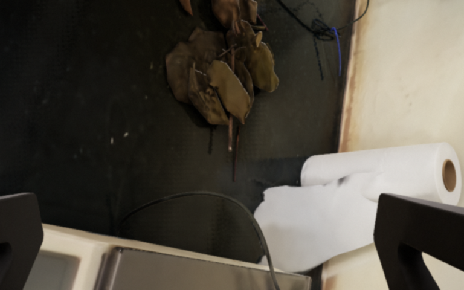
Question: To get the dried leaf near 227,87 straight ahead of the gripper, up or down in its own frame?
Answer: down

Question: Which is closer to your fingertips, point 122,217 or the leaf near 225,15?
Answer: point 122,217

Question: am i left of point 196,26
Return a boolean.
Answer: false

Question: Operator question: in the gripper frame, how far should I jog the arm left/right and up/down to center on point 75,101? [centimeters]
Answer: left 14.1 cm, down 3.8 cm

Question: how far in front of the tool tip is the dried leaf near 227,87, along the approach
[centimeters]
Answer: approximately 36.8 cm

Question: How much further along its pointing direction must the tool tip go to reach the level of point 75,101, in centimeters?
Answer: approximately 26.9 cm

